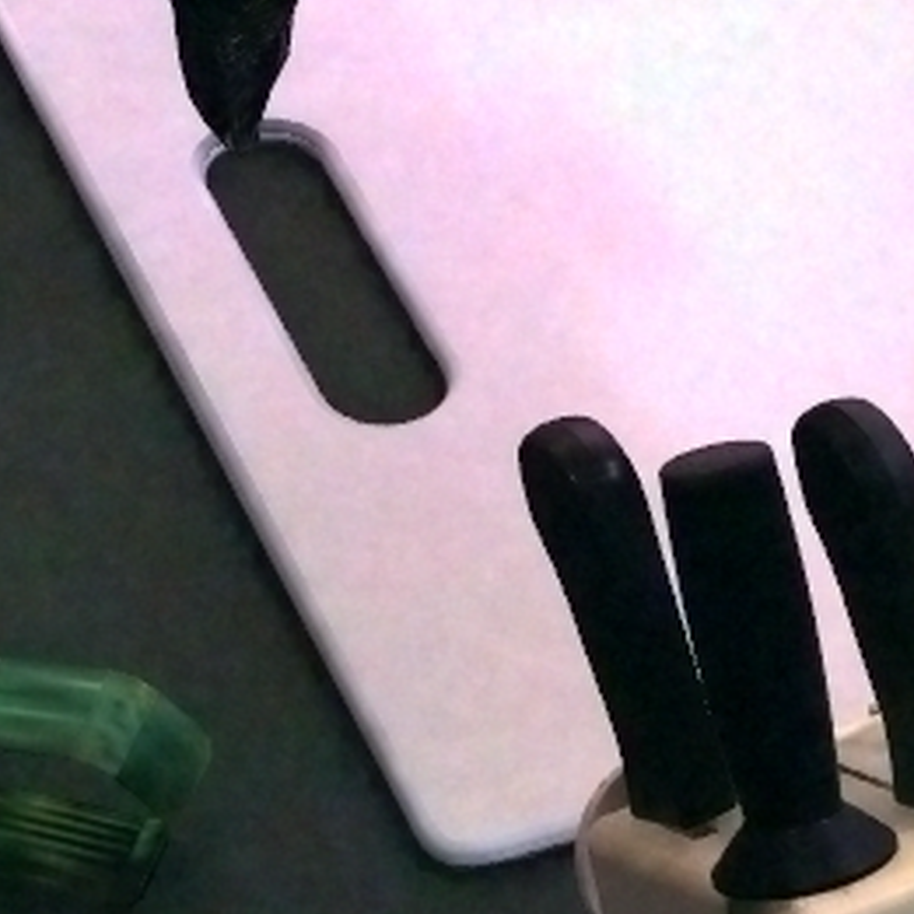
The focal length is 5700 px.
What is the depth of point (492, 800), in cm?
89.9
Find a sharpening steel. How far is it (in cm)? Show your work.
Position in the image: (800, 852)
Edges: (750, 441), (809, 895)
Apparent span = √((809 - 750)² + (895 - 441)²) = 458 px
Actual span ≈ 5.8 cm
Depth = focal length · actual span / apparent span = 5700 · 5.8 / 458 = 72.2 cm
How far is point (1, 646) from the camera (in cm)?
92.7
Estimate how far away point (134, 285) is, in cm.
98.7
